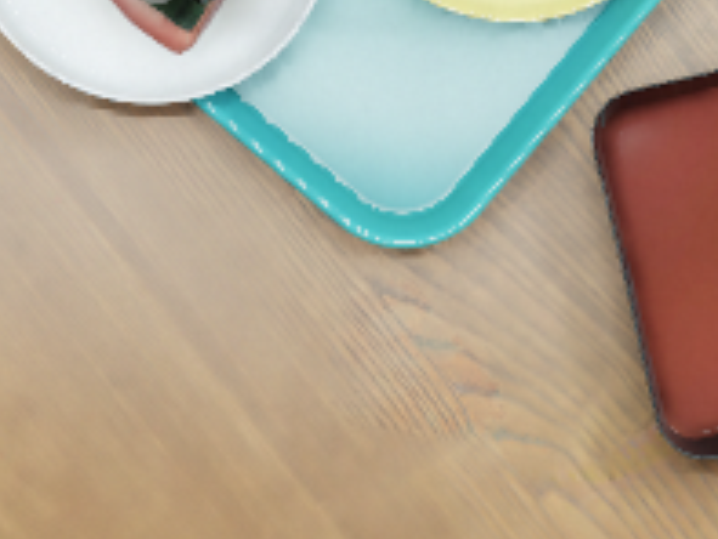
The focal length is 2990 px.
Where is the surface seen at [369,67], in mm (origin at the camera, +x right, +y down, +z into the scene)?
(5, -101, 1496)

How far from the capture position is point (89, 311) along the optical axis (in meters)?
1.49

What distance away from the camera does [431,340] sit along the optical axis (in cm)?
150.2

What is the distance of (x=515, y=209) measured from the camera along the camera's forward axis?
1503 mm

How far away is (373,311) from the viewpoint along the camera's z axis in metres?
1.50

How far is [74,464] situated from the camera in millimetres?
1494

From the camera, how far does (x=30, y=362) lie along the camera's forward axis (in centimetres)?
149.2

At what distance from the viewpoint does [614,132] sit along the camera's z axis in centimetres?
149.5

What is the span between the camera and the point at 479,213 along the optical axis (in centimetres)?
148.3

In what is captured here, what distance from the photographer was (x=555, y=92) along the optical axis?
149.0cm
